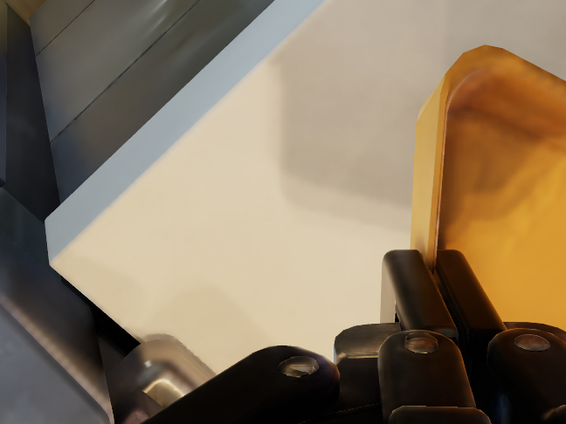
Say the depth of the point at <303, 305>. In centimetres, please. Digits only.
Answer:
27.3
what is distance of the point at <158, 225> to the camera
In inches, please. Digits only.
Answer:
9.9
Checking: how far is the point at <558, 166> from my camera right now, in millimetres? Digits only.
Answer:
179
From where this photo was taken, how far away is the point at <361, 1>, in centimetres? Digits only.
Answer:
24.8
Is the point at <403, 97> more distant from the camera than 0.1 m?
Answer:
Yep.
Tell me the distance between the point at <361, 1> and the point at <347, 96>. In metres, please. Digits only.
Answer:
0.027
